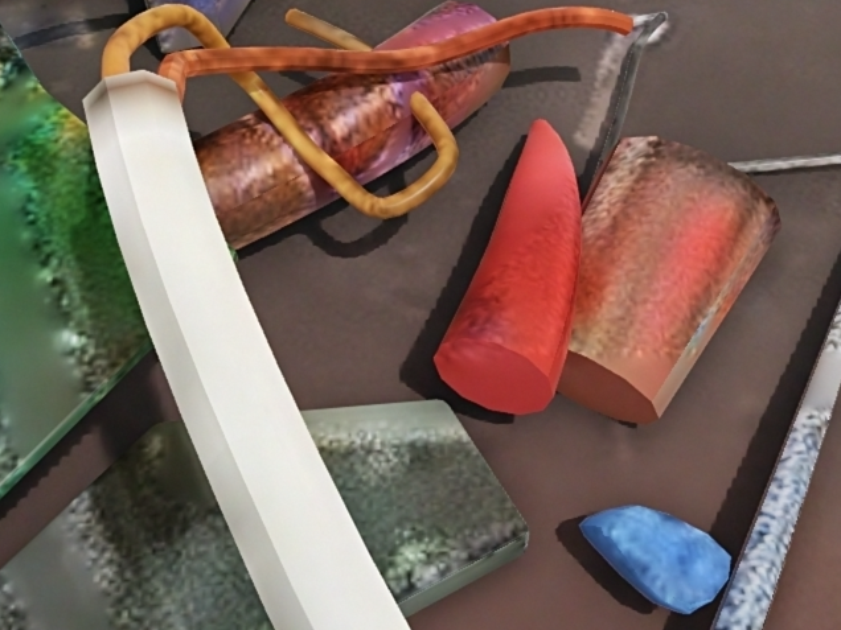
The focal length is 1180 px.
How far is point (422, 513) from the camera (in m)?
0.145
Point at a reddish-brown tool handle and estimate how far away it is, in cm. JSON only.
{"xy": [643, 291], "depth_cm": 15.2}
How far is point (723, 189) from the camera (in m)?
0.159
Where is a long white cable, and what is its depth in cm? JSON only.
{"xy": [279, 489], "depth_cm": 8.3}
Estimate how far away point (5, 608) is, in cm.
13.7
